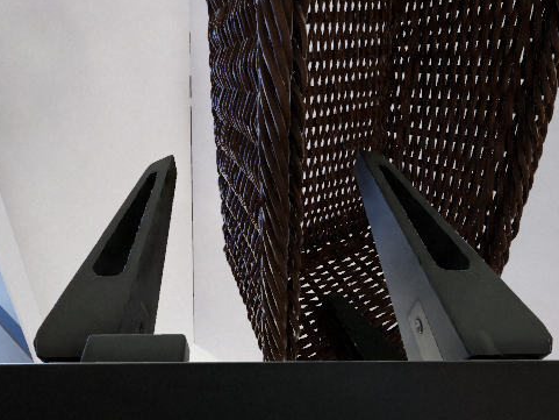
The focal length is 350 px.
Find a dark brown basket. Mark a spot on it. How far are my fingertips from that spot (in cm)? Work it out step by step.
Where the fingertips would meet: pixel (265, 166), depth: about 12.5 cm
Dark brown basket: pixel (251, 34), depth: about 13.9 cm
Ahead = object depth - fingertip depth = 13.9 - 12.5 = 1.4 cm
Right of the fingertips: about -0.4 cm
Down from the fingertips: about -5.4 cm
Distance = sqrt(ahead^2 + right^2 + down^2) = sqrt(1.4^2 + (-0.4)^2 + (-5.4)^2) = 5.6 cm
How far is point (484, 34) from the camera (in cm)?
21.0
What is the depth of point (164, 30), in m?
0.623
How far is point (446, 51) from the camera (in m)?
0.229
